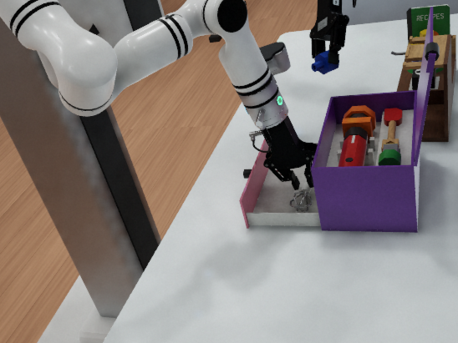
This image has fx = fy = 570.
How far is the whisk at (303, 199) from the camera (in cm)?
92.3
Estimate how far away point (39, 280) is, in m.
2.176
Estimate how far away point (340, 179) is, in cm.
82.1
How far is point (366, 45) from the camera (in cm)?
139.8
